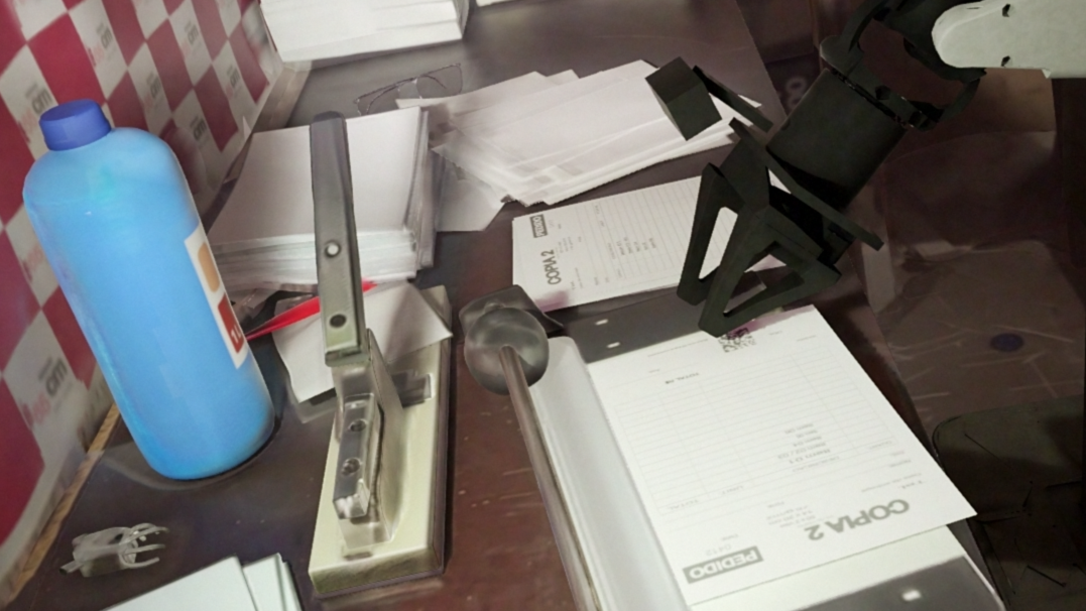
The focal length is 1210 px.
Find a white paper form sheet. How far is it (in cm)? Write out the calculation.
Location: (773, 429)
Edge pixels: (637, 487), (890, 406)
Apparent size = √((890 − 637)² + (487 − 406)²) = 266 px
Real size ≈ 13.7 cm
Depth = focal length × real size / apparent size = 1210 × 13.7 / 266 = 62.3 cm
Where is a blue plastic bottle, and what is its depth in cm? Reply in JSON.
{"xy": [86, 228], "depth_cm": 61.2}
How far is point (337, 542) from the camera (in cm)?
60.5
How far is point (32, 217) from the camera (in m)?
0.62
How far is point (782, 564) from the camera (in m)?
0.54
